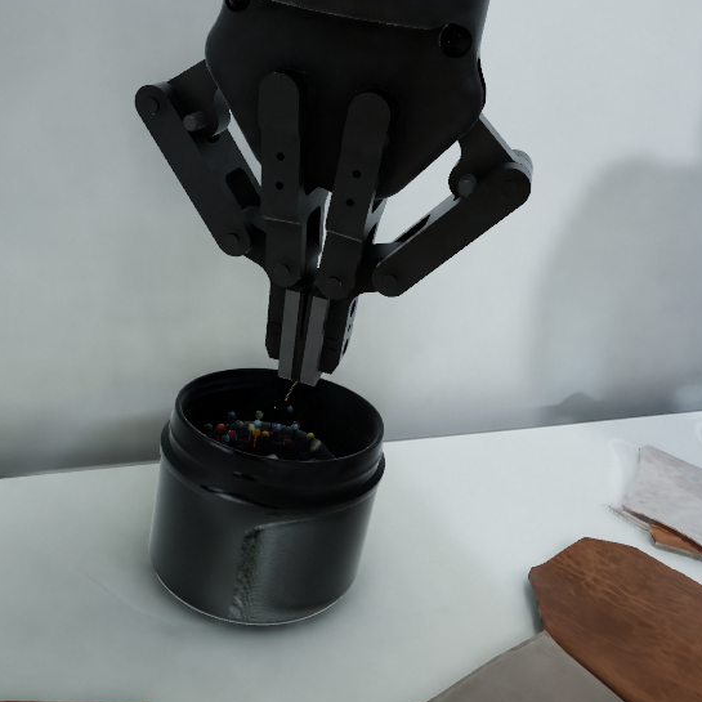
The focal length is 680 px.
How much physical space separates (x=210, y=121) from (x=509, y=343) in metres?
0.281

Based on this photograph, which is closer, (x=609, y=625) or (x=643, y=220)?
(x=609, y=625)

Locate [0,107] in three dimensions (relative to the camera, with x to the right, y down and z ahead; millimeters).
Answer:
(-132, -92, 255)

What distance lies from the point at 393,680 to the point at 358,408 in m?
0.106

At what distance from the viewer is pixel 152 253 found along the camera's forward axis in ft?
1.001

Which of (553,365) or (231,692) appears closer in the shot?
(231,692)

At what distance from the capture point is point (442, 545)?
0.329 meters

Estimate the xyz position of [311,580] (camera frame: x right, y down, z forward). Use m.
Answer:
(-0.014, 0.083, 0.256)

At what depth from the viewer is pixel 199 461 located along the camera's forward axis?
9.60 inches

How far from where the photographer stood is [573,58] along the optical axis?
1.224 feet

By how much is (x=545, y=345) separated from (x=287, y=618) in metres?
0.273

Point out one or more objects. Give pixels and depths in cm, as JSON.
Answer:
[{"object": "brown leather scrap", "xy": [687, 544], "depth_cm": 36.5}]

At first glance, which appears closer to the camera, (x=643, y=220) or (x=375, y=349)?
(x=375, y=349)

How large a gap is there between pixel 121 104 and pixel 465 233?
0.162 meters

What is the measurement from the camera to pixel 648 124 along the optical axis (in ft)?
1.388

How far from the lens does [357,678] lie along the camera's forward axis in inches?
9.70

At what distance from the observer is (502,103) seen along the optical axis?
0.362 m

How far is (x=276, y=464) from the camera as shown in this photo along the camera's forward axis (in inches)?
9.30
